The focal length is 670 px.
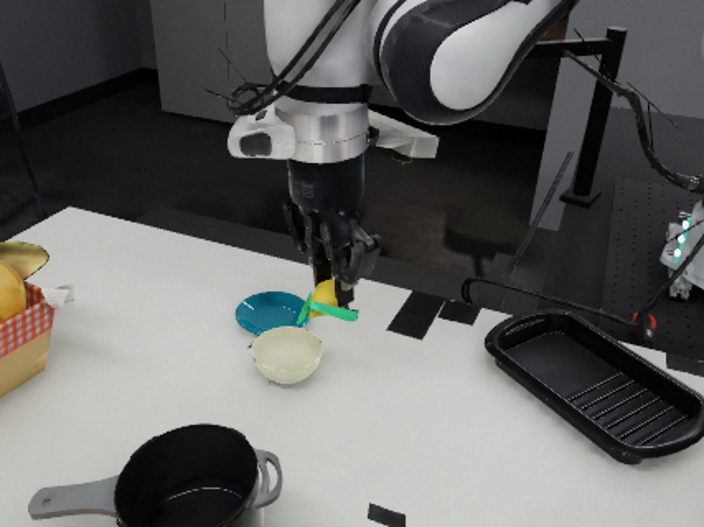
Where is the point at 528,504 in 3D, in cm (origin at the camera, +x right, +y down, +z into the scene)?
(16.8, 23.0, 63.7)

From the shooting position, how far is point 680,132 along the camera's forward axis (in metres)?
1.724

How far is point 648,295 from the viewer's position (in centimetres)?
103.6

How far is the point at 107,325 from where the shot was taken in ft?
2.816

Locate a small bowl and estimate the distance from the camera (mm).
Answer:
[289, 351], 809 mm

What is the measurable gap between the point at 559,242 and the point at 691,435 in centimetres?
56.2

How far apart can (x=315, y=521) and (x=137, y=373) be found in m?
0.294

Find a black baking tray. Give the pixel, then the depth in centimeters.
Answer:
(605,410), 74.7 centimeters

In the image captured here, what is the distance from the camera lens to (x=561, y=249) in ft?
3.872

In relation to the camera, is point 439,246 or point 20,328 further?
point 439,246

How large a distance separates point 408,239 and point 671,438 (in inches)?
80.41

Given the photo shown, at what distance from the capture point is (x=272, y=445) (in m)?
0.691

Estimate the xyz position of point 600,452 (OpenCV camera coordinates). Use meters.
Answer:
(0.261, 0.198, 0.699)

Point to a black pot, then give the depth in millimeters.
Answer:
(220, 470), 619 millimeters

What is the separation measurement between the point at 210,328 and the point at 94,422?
0.194m

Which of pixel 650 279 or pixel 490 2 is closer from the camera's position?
pixel 490 2

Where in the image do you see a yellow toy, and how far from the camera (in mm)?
(322, 297), 722 mm

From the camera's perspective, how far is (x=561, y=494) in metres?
0.649

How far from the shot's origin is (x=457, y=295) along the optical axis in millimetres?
2354

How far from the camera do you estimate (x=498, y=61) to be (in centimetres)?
51.4

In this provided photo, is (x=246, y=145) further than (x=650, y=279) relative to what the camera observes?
No
